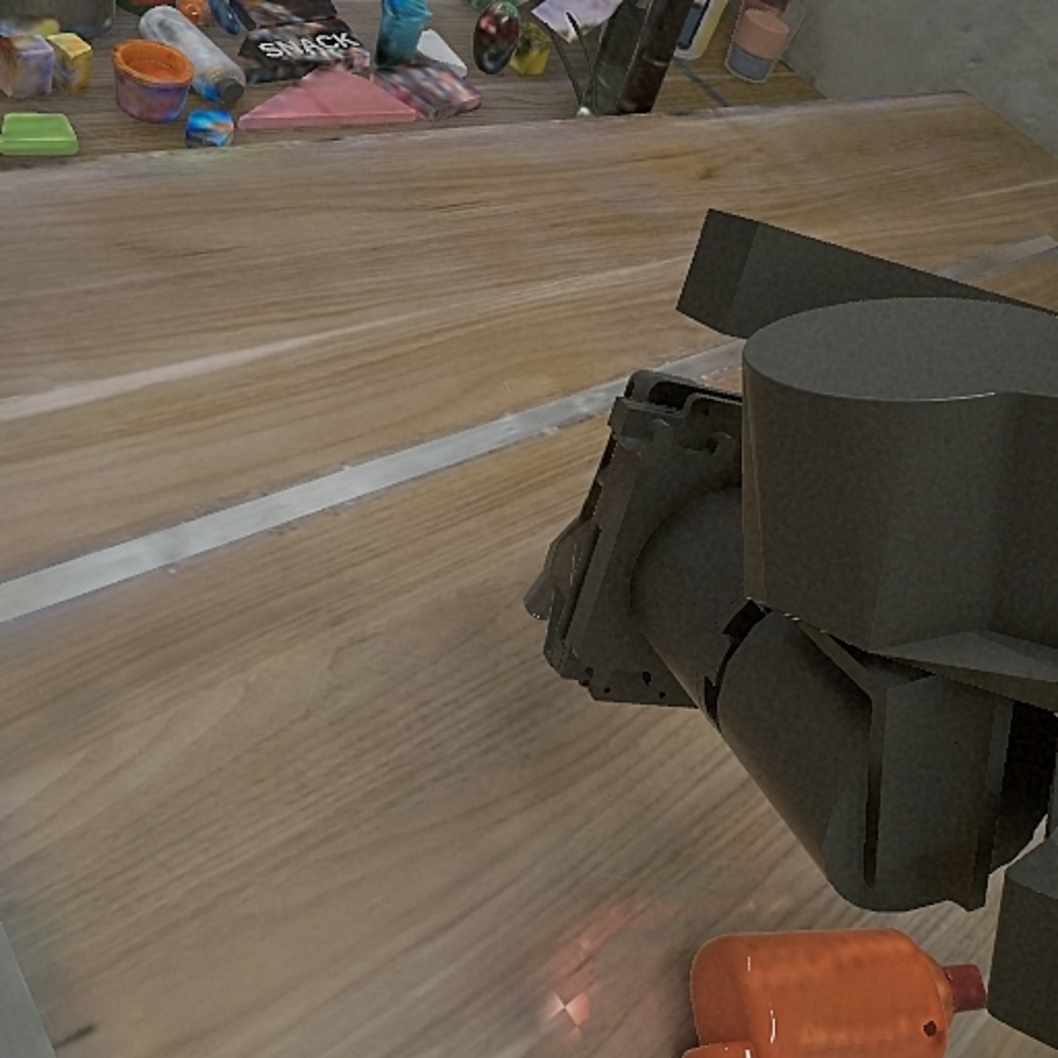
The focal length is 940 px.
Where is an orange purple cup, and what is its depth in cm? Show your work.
Location: (141, 96)
Endpoints: (152, 41), (152, 123)
Span in pixels = 123 − 41 = 82 px
True span ≈ 6.9 cm
Depth = focal length × true span / span in pixels = 940 × 6.9 / 82 = 79.1 cm
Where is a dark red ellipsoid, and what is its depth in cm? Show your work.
Location: (501, 50)
Endpoints: (473, 31), (518, 42)
Span in pixels = √((518 − 473)² + (42 − 31)²) = 46 px
True span ≈ 5.0 cm
Depth = focal length × true span / span in pixels = 940 × 5.0 / 46 = 102.2 cm
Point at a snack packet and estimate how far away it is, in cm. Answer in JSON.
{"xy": [346, 54], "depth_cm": 92.6}
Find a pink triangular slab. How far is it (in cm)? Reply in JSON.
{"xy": [358, 98], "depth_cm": 89.5}
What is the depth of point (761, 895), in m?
0.400
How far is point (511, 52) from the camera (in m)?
1.010
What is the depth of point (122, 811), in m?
0.338
